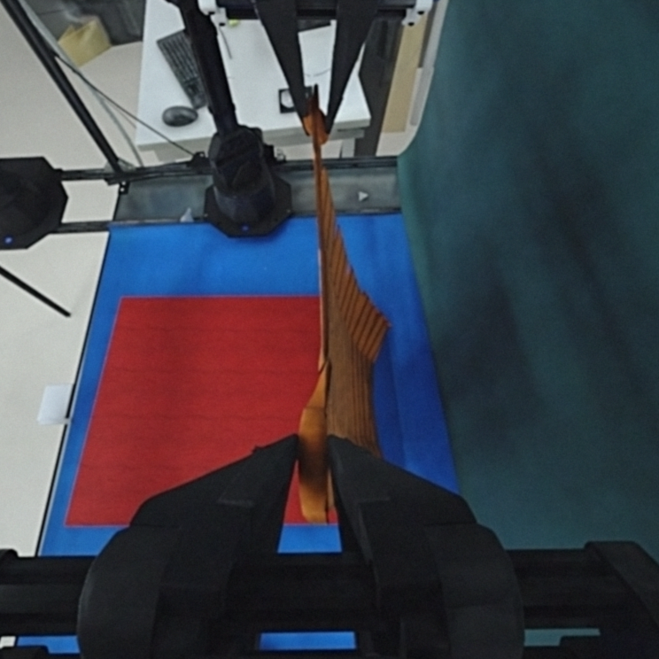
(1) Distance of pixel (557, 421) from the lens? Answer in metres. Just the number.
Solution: 0.385
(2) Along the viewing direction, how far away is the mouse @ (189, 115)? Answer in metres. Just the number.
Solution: 0.992
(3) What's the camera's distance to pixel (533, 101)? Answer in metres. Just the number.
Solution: 0.398
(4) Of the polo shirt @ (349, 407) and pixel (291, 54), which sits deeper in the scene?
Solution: polo shirt @ (349, 407)
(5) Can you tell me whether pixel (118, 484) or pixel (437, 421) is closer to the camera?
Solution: pixel (118, 484)
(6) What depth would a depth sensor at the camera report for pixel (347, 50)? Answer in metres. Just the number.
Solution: 0.242
